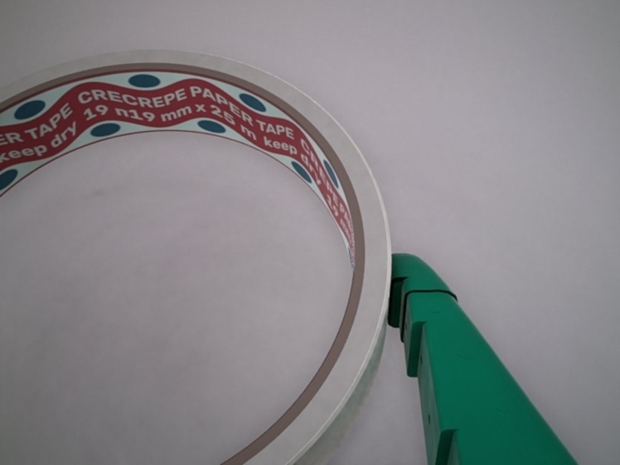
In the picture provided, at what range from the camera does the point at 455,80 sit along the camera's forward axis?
20.1 centimetres

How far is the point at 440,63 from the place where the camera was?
20.4cm

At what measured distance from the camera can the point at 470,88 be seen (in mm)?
199

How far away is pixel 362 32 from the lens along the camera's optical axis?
0.21 metres

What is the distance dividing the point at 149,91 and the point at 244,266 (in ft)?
0.16

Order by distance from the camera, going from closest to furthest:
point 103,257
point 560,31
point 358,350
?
point 358,350 → point 103,257 → point 560,31

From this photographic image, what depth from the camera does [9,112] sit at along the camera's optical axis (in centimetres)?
13.9

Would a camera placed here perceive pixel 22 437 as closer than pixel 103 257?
Yes

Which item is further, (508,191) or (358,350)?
(508,191)

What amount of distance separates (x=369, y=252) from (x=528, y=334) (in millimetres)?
64

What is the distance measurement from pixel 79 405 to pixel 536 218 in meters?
0.11

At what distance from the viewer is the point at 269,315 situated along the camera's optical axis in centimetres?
17.0

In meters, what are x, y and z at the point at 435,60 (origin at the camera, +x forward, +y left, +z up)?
(0.204, -0.035, 0.048)

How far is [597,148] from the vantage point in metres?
0.19

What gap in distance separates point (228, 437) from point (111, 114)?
0.235 feet

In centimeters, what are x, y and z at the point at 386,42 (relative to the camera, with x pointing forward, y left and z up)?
(20.9, -2.2, 5.4)

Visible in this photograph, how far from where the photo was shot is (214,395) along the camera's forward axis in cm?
16.1
